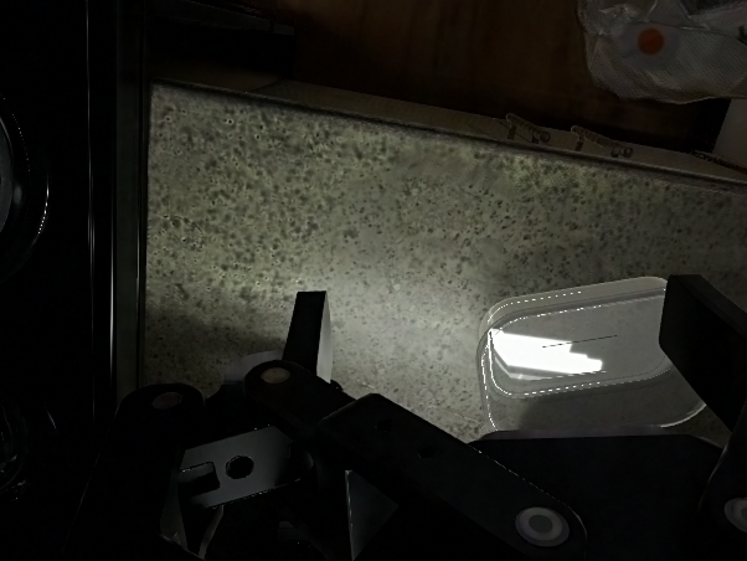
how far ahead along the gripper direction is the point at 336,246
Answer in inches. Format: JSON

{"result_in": 13.9}

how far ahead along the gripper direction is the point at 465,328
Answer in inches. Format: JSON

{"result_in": 13.5}

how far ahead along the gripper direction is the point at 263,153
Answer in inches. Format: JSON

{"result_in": 14.1}

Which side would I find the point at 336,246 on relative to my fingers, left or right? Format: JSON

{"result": "left"}

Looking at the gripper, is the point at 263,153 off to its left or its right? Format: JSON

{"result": "left"}

